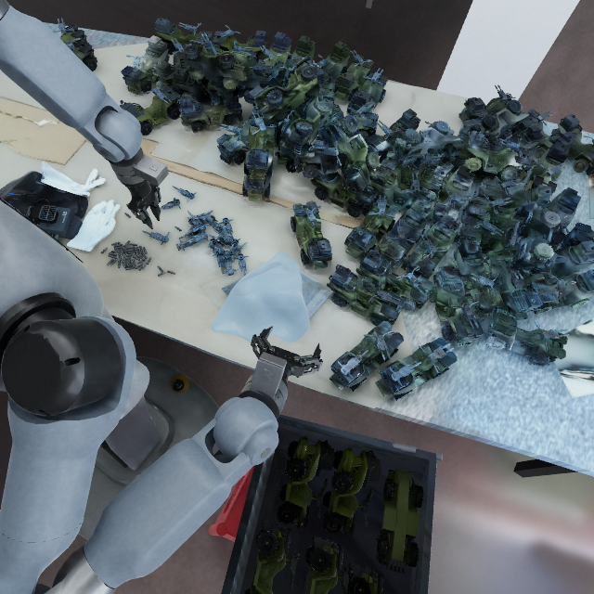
1. Depth check: which is nearer the camera, the green toy vehicle at (551, 344) or the point at (374, 473)?
The point at (374, 473)
2. For this photo, is the point at (38, 156) or the point at (263, 365) closer to the camera?
The point at (263, 365)
3. From this vantage point, how far off is the point at (175, 118)?
~1.352 metres
4. Which is closest to the camera between the point at (385, 264) and the point at (282, 163)?
The point at (385, 264)
5. Estimate depth: the point at (332, 526).
~0.883 metres
